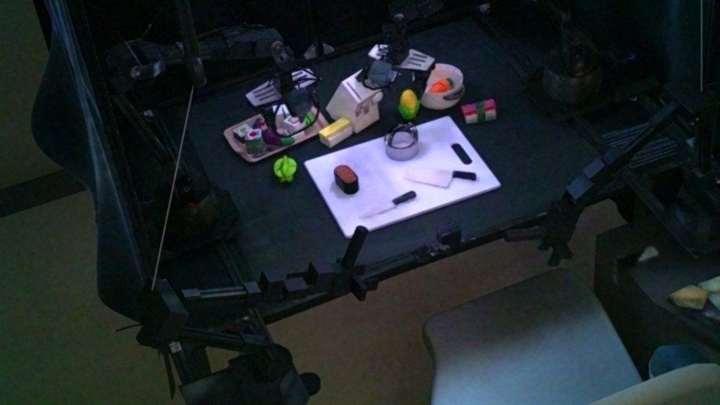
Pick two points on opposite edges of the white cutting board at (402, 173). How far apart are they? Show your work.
Physical size ~ 36.1 cm
Edges: (324, 200), (475, 150)
Size in the image = sqrt((475 - 324)**2 + (200 - 150)**2) = 159 px
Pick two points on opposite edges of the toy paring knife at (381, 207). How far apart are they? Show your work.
Physical size ~ 13.5 cm
Edges: (358, 217), (415, 193)
Size in the image = sqrt((415 - 358)**2 + (217 - 193)**2) = 62 px
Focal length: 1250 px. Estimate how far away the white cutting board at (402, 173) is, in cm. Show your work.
Distance from the camera = focal length * physical size / size in the image = 1250 * 36.1 / 159 = 283.8 cm
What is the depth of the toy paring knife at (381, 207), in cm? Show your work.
Distance from the camera = focal length * physical size / size in the image = 1250 * 13.5 / 62 = 272.2 cm
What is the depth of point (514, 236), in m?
2.335
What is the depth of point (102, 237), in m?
2.062
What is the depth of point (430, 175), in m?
2.738
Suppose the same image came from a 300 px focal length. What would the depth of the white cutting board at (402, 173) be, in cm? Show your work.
Distance from the camera = focal length * physical size / size in the image = 300 * 36.1 / 159 = 68.1 cm
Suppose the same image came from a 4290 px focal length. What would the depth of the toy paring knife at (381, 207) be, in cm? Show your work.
Distance from the camera = focal length * physical size / size in the image = 4290 * 13.5 / 62 = 934.1 cm
